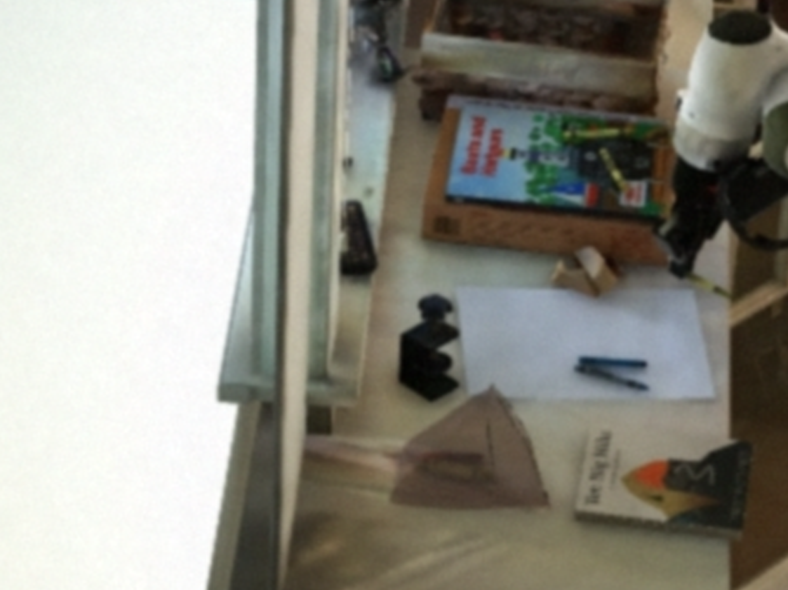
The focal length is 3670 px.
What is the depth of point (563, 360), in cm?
417.6
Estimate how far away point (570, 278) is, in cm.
428.4
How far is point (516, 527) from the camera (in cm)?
392.5
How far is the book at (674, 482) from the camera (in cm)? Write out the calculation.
Real size ≈ 18.0 cm
Opposite edges: (583, 471), (747, 491)
Apparent size = √((747 − 583)² + (491 − 471)²) = 165 px
Distance from the camera = focal length × real size / apparent size = 3670 × 18.0 / 165 = 400.4 cm
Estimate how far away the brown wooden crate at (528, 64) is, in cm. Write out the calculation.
Real size ≈ 29.8 cm
Opposite edges: (421, 40), (662, 68)
Apparent size = √((662 − 421)² + (68 − 40)²) = 243 px
Distance from the camera = focal length × real size / apparent size = 3670 × 29.8 / 243 = 450.1 cm
